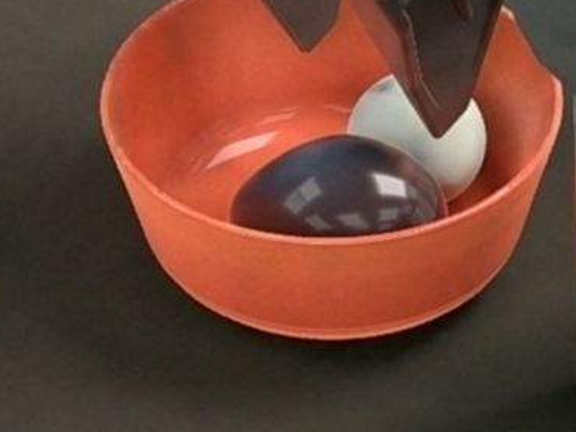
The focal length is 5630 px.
### the depth at point x=391, y=10? [cm] Roughly is fine. Spell it out.
one hundred thirty-six centimetres

### At what distance from the camera does point x=409, y=241 appear? [cm] Roughly is fine. Spell it out.
one hundred thirty-nine centimetres

### Report the depth value at point x=118, y=366. [cm] Roughly is fine. Spell it out.
one hundred forty-two centimetres

### Tell me the distance from the camera to point x=94, y=19. [cm] Roughly is fine. Spell it out.
one hundred fifty-three centimetres

### distance from point x=409, y=241 to point x=294, y=161? [cm] Roughly is fine. Spell it out.
five centimetres

### What's the camera depth reading for point x=345, y=10? [cm] Roughly is fine. Spell it out.
one hundred forty-eight centimetres

### What's the depth to point x=172, y=85? [cm] Roughly is fine. Spell it out.
one hundred forty-six centimetres

### distance from camera to point x=294, y=161? [cm] Roughly is fine. Spell it out.
one hundred forty-two centimetres

